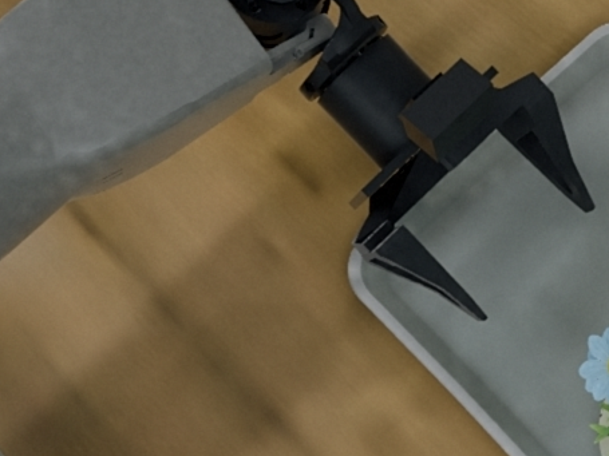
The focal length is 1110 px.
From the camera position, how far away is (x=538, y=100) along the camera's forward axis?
606 mm

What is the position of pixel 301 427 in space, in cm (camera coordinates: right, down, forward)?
(-0.1, 12.7, 71.1)

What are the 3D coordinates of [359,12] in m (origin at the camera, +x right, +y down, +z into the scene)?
(0.030, -0.116, 0.598)

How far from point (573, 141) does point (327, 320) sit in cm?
20.6

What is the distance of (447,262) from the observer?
0.726 metres

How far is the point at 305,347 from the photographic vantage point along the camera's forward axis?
28.68 inches

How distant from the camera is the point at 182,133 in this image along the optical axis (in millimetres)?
594

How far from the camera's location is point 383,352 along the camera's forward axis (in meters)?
0.718

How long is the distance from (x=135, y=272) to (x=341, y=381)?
16.2 centimetres

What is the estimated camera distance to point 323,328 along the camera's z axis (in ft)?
2.397

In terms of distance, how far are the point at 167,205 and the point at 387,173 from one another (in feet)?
0.756

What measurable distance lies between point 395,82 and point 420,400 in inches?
8.44

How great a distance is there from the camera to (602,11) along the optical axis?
2.532ft

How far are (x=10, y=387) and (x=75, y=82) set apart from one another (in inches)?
11.21

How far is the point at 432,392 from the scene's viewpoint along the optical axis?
70.3 centimetres

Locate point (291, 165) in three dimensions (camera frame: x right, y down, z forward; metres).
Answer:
(-0.009, -0.044, 0.775)

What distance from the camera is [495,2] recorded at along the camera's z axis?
79.0 centimetres
